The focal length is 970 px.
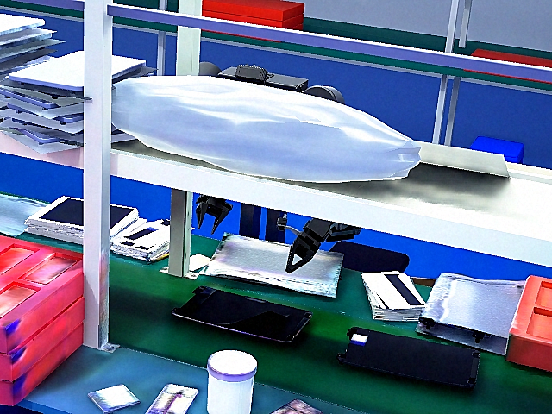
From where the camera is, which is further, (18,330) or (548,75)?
(18,330)

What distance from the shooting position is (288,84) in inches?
115.55

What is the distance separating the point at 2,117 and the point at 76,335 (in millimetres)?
584

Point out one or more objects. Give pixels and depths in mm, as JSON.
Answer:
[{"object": "red slotted tray", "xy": [544, 329], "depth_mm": 2556}, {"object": "upright post", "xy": [178, 241], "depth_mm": 2789}]

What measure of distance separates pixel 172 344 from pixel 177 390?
0.760 ft

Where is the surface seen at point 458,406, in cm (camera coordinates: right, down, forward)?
(42.7, 46.8, 228.4)

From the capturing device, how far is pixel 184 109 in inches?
85.66

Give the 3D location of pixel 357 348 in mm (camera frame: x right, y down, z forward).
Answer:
(206, 356, 2459)

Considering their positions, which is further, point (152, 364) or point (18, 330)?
point (152, 364)

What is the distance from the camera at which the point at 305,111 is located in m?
2.108

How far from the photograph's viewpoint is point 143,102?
2.234m

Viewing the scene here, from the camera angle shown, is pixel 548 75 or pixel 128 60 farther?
pixel 128 60

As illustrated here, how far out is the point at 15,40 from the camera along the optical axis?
8.017 ft

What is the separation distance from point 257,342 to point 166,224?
0.716 m

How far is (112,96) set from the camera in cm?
228.6

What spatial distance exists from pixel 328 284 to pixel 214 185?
28.06 inches

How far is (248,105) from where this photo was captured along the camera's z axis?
7.002ft

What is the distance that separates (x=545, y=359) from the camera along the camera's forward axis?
96.64 inches
